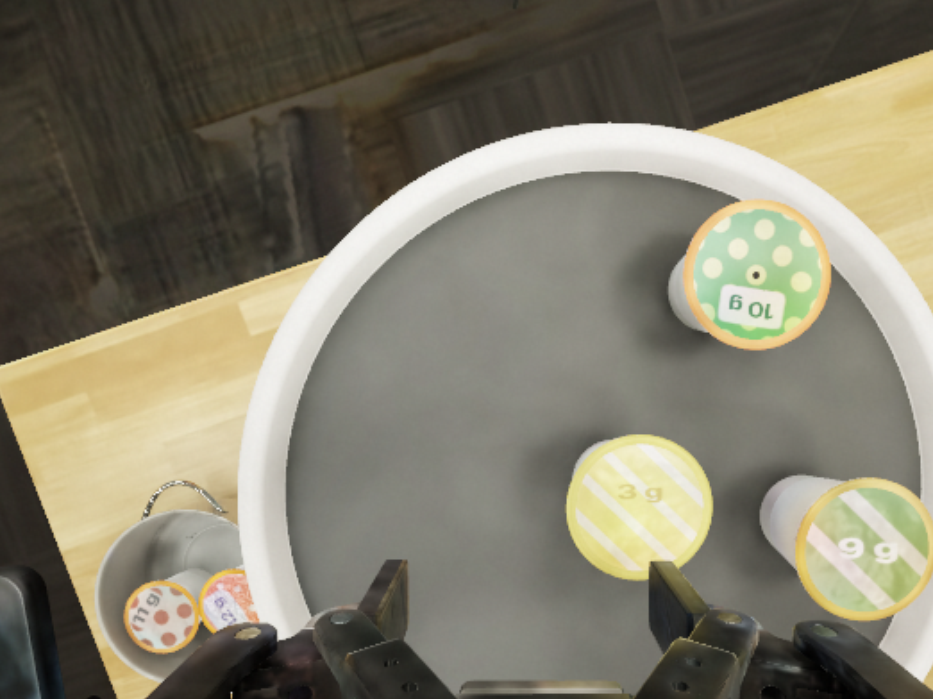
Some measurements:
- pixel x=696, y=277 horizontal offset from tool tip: Right 0.06 meters.
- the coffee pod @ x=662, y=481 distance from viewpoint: 0.19 meters.
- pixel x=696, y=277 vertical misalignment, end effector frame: Up 0.10 meters.
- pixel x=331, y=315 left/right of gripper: Left.
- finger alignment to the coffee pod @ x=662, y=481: Right 0.05 meters / up 0.03 meters.
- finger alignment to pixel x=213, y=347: Left 0.23 meters / up 0.08 meters.
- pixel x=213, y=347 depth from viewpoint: 0.41 meters.
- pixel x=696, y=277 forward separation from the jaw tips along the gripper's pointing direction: 0.01 meters.
